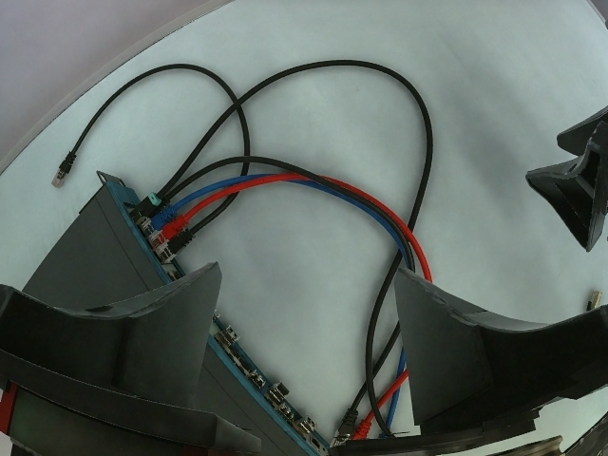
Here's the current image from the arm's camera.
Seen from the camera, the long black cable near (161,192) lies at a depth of 252 mm.
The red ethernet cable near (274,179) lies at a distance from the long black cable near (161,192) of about 99 mm.
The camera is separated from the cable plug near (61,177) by 284 mm.
